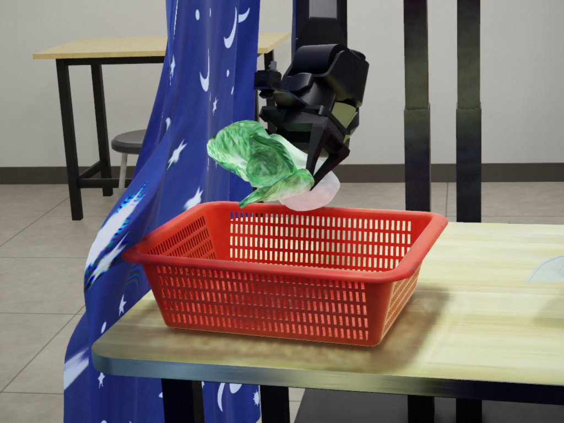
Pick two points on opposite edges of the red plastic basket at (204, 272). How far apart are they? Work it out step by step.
True size ≈ 33.5 cm
Edge pixels: (142, 265), (417, 280)
Size in pixels = √((417 - 142)² + (280 - 265)²) = 275 px
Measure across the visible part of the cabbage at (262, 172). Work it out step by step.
True size ≈ 16.4 cm
Edge pixels: (211, 137), (314, 209)
Size in pixels = √((314 - 211)² + (209 - 137)²) = 126 px
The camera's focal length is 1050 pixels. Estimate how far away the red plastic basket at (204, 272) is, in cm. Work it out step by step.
Distance from the camera = focal length × true size / size in pixels = 1050 × 33.5 / 275 = 127.9 cm
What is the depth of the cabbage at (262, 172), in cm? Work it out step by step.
Distance from the camera = focal length × true size / size in pixels = 1050 × 16.4 / 126 = 136.7 cm
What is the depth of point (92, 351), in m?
1.24
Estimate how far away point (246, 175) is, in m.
1.30
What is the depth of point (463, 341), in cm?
121.5
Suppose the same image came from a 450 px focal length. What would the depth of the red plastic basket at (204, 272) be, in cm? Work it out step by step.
Distance from the camera = focal length × true size / size in pixels = 450 × 33.5 / 275 = 54.8 cm
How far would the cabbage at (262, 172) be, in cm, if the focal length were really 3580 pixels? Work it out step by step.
Distance from the camera = focal length × true size / size in pixels = 3580 × 16.4 / 126 = 466.0 cm
